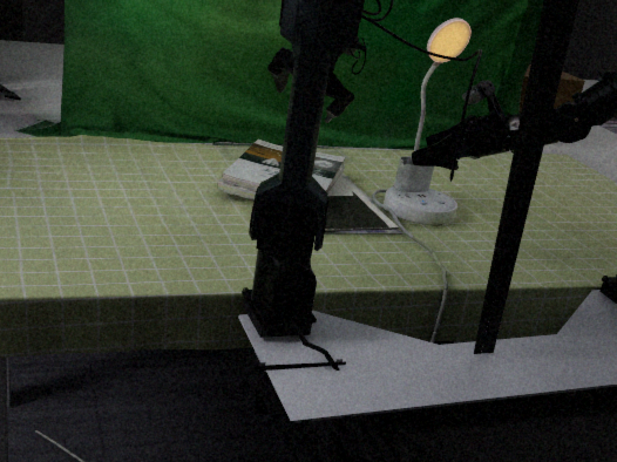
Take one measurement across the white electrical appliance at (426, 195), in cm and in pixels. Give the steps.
Real span: about 12.9 cm
Opposite edges: (394, 182), (457, 208)
Span in the image = sqrt((457 - 394)^2 + (208 - 182)^2) = 68 px
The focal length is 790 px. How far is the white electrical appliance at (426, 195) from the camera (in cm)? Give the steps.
Depth = focal length * real span / span in the image = 790 * 12.9 / 68 = 149.9 cm
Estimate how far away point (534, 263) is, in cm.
135.1
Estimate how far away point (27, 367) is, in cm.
219.0
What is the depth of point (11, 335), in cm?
106.3
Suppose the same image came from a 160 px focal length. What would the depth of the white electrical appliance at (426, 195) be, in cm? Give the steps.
Depth = focal length * real span / span in the image = 160 * 12.9 / 68 = 30.4 cm
